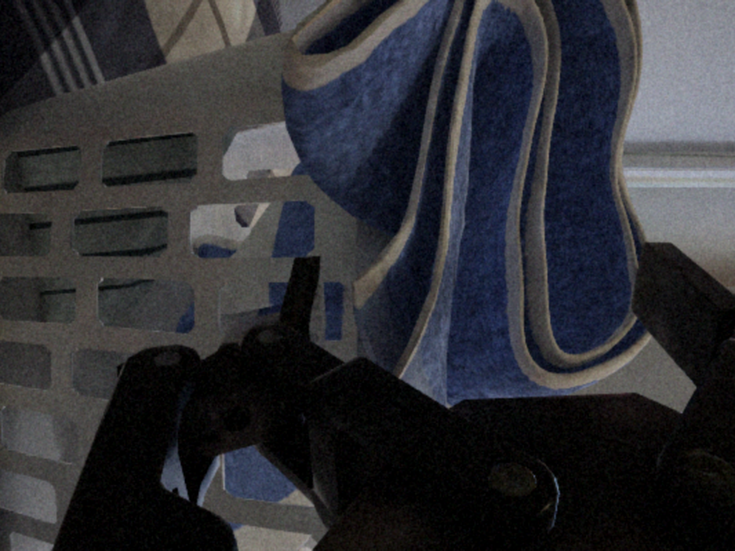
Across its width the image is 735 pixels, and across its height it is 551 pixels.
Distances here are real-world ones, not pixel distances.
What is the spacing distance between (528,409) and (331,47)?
9.9 centimetres

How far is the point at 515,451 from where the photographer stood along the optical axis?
3.15 inches

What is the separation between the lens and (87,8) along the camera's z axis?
356 millimetres

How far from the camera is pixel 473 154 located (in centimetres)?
25.7

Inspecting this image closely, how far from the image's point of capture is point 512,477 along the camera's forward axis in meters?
0.076

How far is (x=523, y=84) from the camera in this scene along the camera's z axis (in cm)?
22.0

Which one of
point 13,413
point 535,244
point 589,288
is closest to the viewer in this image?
point 535,244

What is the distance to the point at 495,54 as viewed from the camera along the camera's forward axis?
8.60 inches

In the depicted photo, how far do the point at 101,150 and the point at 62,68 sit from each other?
11.2 centimetres

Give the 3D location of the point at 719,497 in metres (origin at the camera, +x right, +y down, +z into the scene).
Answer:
(0.042, 0.027, 0.071)

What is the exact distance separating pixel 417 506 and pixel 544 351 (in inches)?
4.67

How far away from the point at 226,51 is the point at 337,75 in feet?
0.525

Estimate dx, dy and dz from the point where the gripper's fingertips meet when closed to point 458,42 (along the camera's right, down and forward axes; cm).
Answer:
(-0.2, -6.9, 1.3)

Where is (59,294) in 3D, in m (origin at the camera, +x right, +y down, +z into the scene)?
(-0.184, 0.011, 0.360)

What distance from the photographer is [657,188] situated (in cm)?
156.7

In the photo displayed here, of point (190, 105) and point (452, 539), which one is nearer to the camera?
point (452, 539)

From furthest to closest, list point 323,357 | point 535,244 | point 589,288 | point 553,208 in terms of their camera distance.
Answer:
1. point 553,208
2. point 589,288
3. point 535,244
4. point 323,357

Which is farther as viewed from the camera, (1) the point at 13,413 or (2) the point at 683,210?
(2) the point at 683,210

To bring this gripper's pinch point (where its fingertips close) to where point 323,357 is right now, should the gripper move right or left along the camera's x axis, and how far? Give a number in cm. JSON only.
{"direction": "left", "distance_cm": 3.9}

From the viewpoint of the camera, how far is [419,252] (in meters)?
0.173

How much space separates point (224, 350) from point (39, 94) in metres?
0.298

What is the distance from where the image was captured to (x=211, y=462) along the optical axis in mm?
118

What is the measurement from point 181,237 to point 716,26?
4.369ft

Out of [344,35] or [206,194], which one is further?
[206,194]

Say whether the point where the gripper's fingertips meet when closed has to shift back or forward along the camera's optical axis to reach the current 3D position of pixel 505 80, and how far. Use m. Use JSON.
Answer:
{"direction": "forward", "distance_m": 0.053}

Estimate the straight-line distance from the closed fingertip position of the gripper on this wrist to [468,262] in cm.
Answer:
5.2

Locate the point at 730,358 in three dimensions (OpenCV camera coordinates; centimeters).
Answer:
(5.9, 1.4, 9.7)
